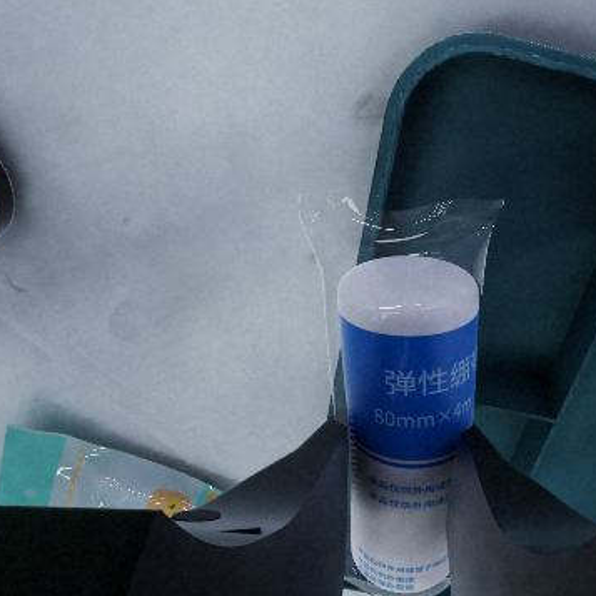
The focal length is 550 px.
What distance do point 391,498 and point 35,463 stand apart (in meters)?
0.184

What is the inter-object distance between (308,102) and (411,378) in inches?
3.84

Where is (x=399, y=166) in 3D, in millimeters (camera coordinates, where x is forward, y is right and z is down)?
(170, 34, -40)

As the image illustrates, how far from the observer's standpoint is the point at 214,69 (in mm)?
173

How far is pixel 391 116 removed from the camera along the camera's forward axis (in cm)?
13.7

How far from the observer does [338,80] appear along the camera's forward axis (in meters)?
0.165

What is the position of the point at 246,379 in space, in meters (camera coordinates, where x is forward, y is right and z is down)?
(0.226, -0.017, 0.034)

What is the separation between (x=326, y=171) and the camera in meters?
0.179

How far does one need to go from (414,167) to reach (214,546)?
0.142 meters

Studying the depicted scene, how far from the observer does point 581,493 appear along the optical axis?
8.42 inches

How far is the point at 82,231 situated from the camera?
20.9cm

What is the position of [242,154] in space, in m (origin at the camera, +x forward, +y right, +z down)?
(0.183, -0.014, -0.044)

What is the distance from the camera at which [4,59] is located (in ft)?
0.614

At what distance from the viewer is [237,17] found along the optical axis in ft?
0.541

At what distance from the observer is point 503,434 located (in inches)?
8.20
